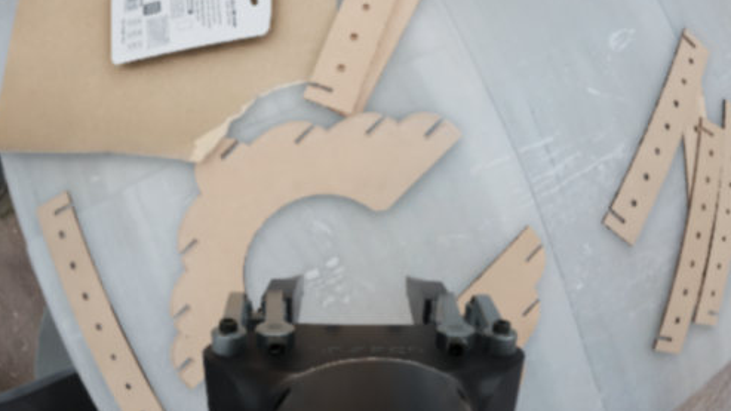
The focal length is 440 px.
Distance from the fingertips to the brown holed strip seen at <656, 132>: 26.0 centimeters.
The arm brings its fingertips to the spot at pixel <125, 110> by translating the gripper 15.8 centimeters left, 10.0 centimeters up and 5.4 centimeters forward.
The lateral move that lines the hand up with the spot at pixel <356, 189> is 0.3 centimeters right.
Pointing the fingers straight at the spot at pixel <347, 71> calls for a shift of 0.2 centimeters left and 12.1 centimeters up.
